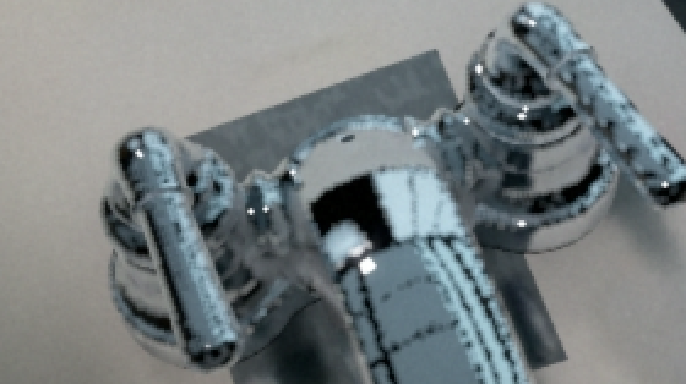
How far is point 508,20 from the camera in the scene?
1.008 ft

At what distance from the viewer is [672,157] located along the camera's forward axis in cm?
27.1

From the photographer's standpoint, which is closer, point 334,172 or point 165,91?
point 334,172

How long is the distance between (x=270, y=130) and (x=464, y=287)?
12.8 cm

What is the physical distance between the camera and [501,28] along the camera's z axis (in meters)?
0.310

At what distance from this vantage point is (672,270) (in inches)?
13.94

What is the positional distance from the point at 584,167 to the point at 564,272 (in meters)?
0.033

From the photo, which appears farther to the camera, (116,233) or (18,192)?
(18,192)

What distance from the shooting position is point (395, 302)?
28.9 cm

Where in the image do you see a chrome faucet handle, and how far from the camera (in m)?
(180, 206), 0.287 m

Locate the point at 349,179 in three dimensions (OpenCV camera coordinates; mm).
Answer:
(2, -3, 325)

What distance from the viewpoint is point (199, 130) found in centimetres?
40.1

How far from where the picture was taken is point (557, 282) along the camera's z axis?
35.7 cm

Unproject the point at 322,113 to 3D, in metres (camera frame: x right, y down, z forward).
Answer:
(-0.007, -0.026, 0.398)

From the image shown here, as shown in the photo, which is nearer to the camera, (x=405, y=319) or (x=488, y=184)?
(x=405, y=319)

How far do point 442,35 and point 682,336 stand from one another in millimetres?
131

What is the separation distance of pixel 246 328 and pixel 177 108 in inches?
3.76

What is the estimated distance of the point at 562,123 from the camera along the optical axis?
32.3cm
